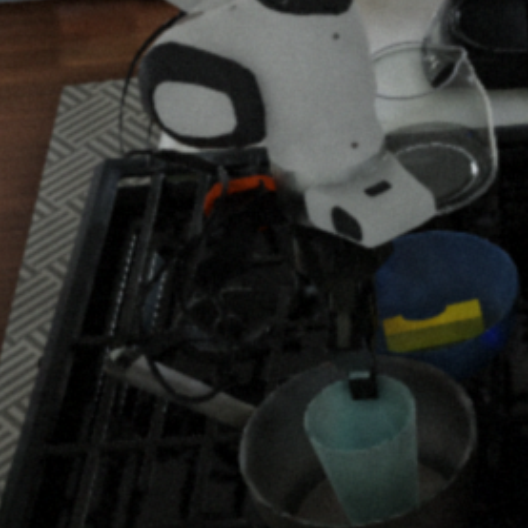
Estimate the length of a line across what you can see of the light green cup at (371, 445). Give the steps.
True span: about 7.8 cm
Endpoints: (324, 466), (415, 426)
Apparent span = sqrt((415 - 324)^2 + (466 - 426)^2) = 99 px
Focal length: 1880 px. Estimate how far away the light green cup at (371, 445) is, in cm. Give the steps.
Depth = focal length * true span / apparent span = 1880 * 7.8 / 99 = 148.1 cm
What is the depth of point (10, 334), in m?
3.295
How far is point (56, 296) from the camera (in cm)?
336.4
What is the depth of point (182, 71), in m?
1.362
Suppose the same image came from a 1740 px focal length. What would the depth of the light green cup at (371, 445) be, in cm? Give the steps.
Depth = focal length * true span / apparent span = 1740 * 7.8 / 99 = 137.1 cm
